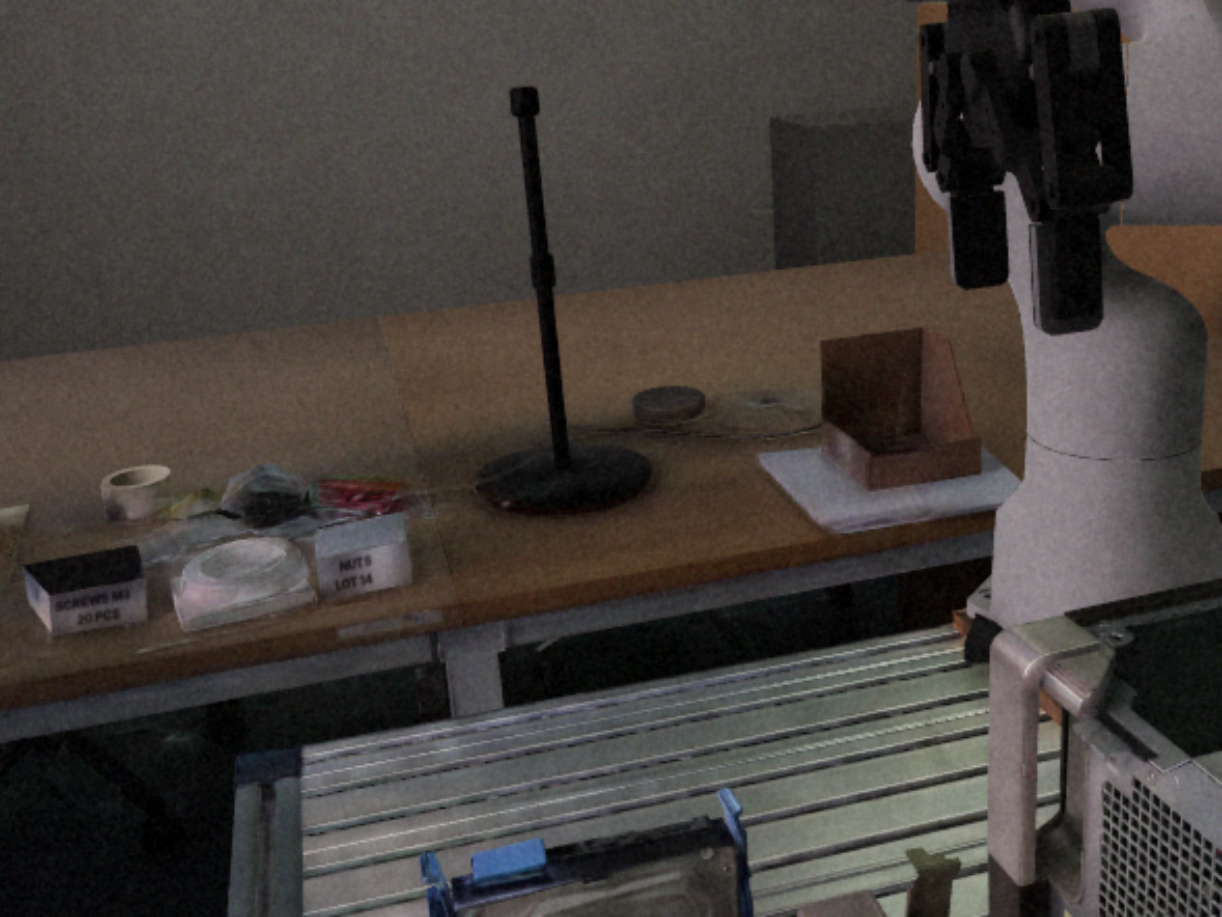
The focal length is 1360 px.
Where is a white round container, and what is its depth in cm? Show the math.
Position in the image: (268, 577)
Edge pixels: (172, 595), (309, 565)
Span in pixels = sqrt((309 - 172)**2 + (595 - 565)**2) = 140 px
Real span ~ 12.4 cm
Depth = focal length * real span / span in pixels = 1360 * 12.4 / 140 = 120.5 cm
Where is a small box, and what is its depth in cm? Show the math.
Position in the image: (386, 552)
Edge pixels: (317, 565), (412, 546)
Span in pixels = sqrt((412 - 317)**2 + (565 - 546)**2) = 97 px
Real span ~ 8.9 cm
Depth = focal length * real span / span in pixels = 1360 * 8.9 / 97 = 124.8 cm
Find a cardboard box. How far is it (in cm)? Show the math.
Position in the image: (870, 386)
Edge pixels: (822, 419), (964, 400)
Span in pixels = sqrt((964 - 822)**2 + (419 - 400)**2) = 143 px
Real span ~ 16.1 cm
Depth = focal length * real span / span in pixels = 1360 * 16.1 / 143 = 153.1 cm
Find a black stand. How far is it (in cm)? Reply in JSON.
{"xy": [528, 492], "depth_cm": 144.8}
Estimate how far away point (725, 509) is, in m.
1.421
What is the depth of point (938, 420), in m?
1.532
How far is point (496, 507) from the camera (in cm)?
144.5
